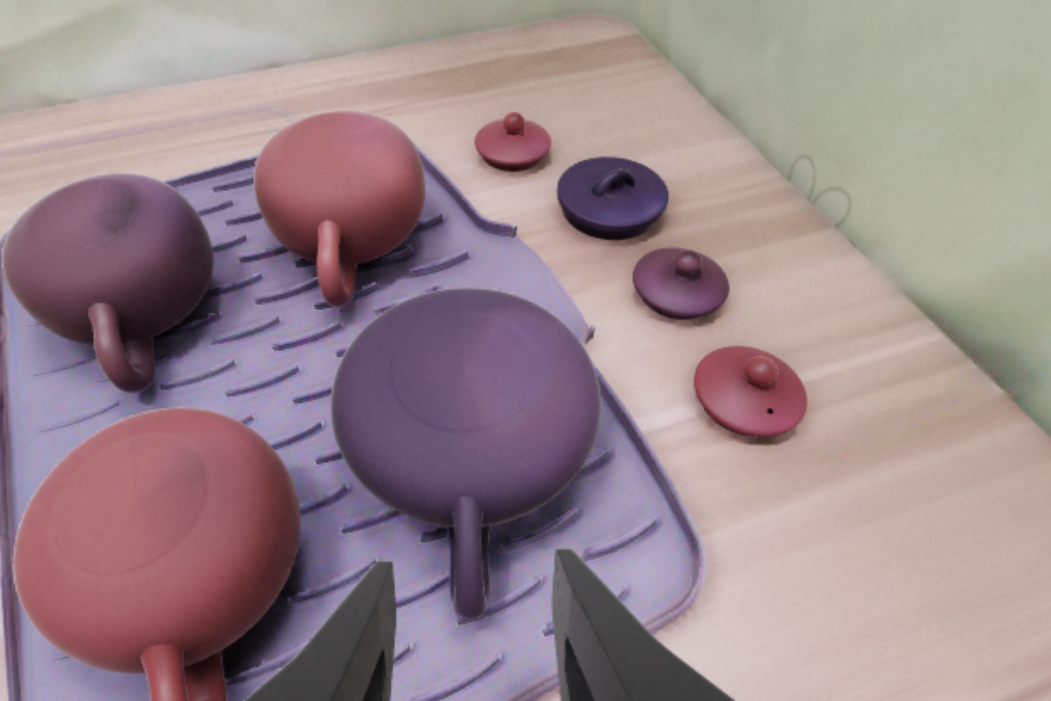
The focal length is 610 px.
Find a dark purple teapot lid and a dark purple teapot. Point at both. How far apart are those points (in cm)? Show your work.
Dark purple teapot lid: pixel (607, 210), depth: about 31.7 cm
Dark purple teapot: pixel (471, 387), depth: about 20.4 cm
Difference across the image: about 11.5 cm
Depth difference = 31.7 - 20.4 = 11.3 cm
Straight-line distance = sqrt(difference across the image^2 + depth difference^2) = sqrt(11.5^2 + 11.3^2) = 16.1 cm
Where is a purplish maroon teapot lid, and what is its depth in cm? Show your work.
Location: (677, 291)
Edge pixels: (632, 283), (729, 283)
Apparent size = 729 - 632 = 97 px
True size: about 4.6 cm
Distance = focal length * true size / apparent size = 610 * 4.6 / 97 = 28.9 cm
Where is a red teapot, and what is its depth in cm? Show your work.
Location: (136, 501)
Edge pixels: (64, 457), (251, 626)
Apparent size = sqrt((251 - 64)^2 + (626 - 457)^2) = 252 px
True size: about 7.7 cm
Distance = focal length * true size / apparent size = 610 * 7.7 / 252 = 18.6 cm
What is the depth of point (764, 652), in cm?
20.5
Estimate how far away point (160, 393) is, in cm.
26.4
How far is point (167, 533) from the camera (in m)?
0.17
